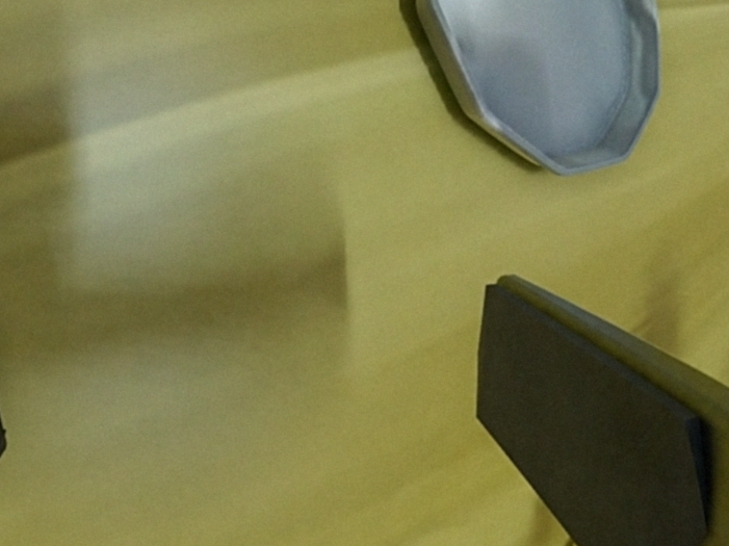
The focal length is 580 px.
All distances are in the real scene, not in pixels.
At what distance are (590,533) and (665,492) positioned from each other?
0.016 metres

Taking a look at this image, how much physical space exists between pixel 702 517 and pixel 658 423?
0.010 meters

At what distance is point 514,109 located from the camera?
169 millimetres

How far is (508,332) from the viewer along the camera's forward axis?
0.085 metres

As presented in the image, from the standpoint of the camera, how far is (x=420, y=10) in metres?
0.146

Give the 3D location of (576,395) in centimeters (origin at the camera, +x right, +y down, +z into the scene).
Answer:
(2.6, 1.5, 6.7)

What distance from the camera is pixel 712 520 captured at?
4.5 centimetres

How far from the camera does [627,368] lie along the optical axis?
0.195ft

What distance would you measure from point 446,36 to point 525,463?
0.106 metres

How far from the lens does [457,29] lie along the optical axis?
0.512 feet

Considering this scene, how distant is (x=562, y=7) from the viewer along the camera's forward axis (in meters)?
0.175

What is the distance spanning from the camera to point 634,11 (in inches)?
7.49

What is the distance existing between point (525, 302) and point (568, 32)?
135 mm

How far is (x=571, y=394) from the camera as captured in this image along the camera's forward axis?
2.67 inches

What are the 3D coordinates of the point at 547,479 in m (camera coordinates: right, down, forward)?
(0.026, 0.028, 0.073)

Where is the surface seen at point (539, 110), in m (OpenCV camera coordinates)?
(0.057, -0.050, 0.174)
